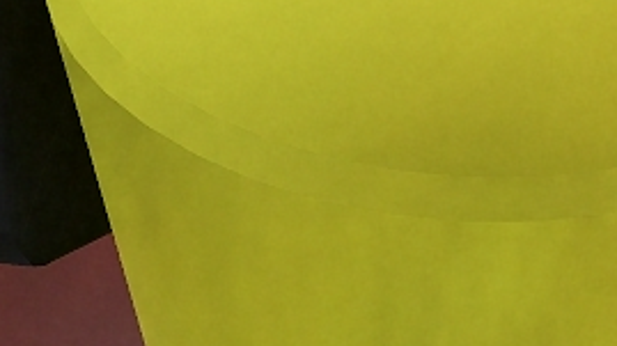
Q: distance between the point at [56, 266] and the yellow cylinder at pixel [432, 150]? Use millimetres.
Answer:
211 millimetres.
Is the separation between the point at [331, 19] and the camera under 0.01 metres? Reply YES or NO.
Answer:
NO.
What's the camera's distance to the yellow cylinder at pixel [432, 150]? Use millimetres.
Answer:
21 millimetres.
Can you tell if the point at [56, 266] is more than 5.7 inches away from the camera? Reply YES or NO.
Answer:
YES.
